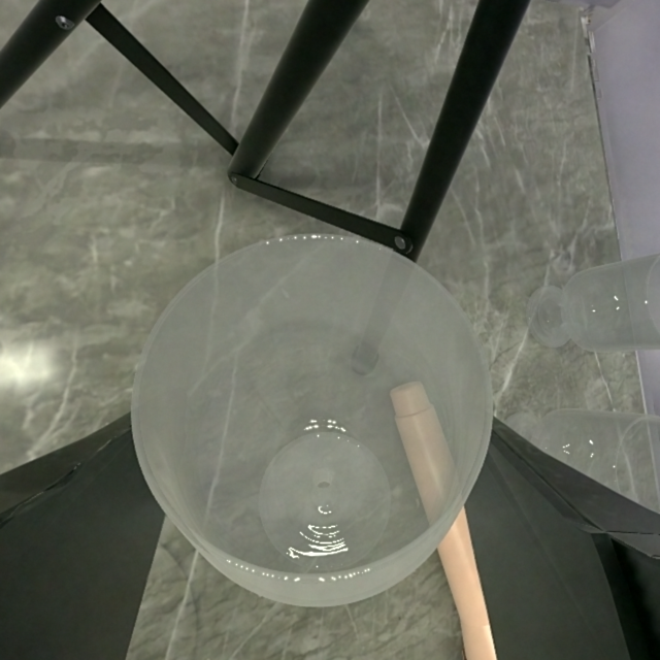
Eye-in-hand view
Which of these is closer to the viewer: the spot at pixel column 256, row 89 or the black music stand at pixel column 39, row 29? The black music stand at pixel column 39, row 29
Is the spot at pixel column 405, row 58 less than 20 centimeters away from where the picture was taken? No
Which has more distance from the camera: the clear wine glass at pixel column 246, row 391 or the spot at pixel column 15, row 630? The clear wine glass at pixel column 246, row 391
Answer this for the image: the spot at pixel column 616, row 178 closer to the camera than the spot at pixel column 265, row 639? No
